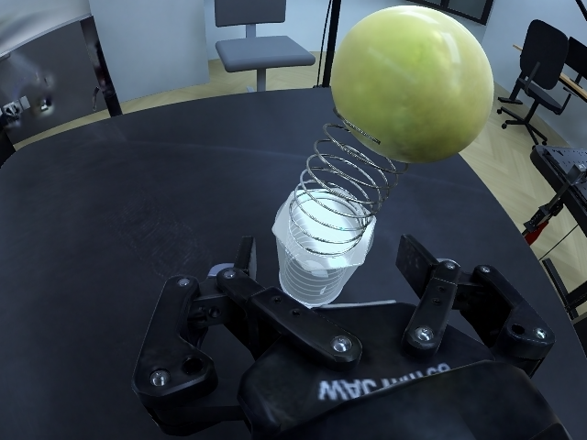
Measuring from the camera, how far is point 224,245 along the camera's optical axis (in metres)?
0.223

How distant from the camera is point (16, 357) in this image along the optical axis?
0.435 feet

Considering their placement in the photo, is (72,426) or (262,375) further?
(72,426)

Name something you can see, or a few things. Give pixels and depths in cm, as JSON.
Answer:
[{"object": "toy", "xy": [426, 70], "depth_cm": 7.5}]

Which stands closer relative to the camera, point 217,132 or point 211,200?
point 211,200

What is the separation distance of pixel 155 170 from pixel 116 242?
9.3cm

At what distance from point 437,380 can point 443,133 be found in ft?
0.267

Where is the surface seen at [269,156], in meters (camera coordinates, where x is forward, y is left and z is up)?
(0.296, 0.026, 0.068)

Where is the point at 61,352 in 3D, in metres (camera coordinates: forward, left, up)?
(0.148, 0.179, -0.102)

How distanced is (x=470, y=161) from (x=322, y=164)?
1.756m

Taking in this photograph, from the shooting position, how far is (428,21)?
2.87 inches

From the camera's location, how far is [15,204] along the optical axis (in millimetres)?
229

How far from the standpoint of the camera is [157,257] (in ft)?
0.690

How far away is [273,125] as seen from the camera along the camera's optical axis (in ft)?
1.098

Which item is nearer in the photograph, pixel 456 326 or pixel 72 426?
pixel 72 426

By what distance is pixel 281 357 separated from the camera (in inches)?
2.90

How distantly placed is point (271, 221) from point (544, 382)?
0.296 metres

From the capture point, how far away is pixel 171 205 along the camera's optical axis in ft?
0.803
